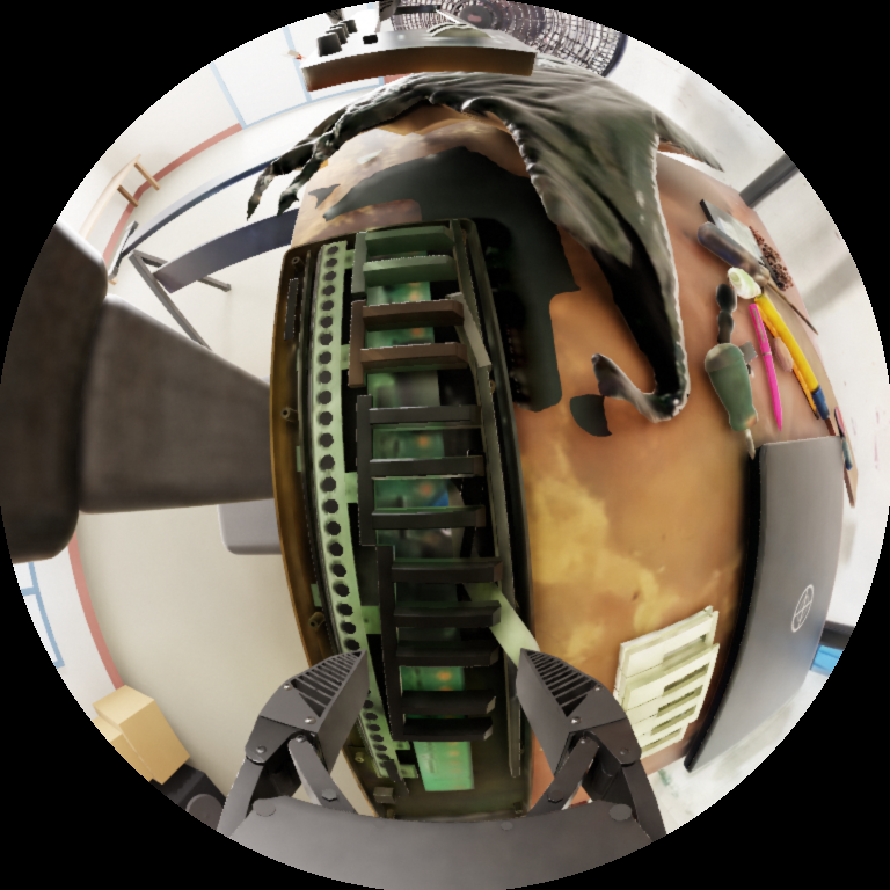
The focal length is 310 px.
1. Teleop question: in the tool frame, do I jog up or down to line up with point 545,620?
Up.
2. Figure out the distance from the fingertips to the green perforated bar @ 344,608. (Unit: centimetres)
5.9 centimetres.
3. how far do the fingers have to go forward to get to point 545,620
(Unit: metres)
0.021 metres.
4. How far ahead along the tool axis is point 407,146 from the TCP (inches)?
0.8 inches.
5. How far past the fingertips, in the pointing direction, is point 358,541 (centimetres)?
1.8 centimetres.
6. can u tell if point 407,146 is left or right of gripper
Left.
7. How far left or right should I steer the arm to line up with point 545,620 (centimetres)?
Right 5.9 centimetres.
